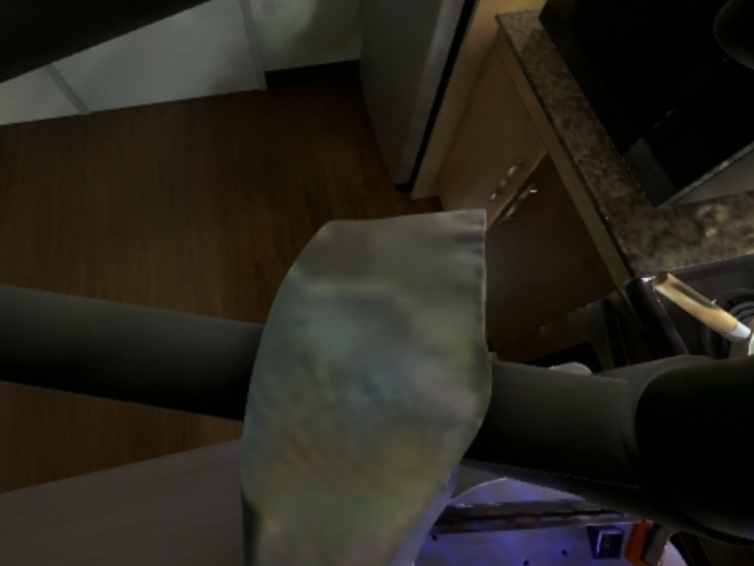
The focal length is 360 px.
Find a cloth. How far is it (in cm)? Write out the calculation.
Pixel: (366, 363)
Edge pixels: (244, 427), (479, 427)
Span in the image = 479 − 244 = 235 px
Physical span ≈ 3.7 cm
Depth = focal length × physical span ÷ span in the image = 360 × 3.7 ÷ 235 = 5.7 cm
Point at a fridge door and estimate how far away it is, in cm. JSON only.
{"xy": [406, 48], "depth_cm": 122.5}
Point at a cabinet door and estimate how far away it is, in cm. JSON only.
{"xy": [492, 176], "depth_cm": 119.9}
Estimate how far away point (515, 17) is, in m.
0.981
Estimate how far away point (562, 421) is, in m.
0.070
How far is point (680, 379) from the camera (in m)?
0.063
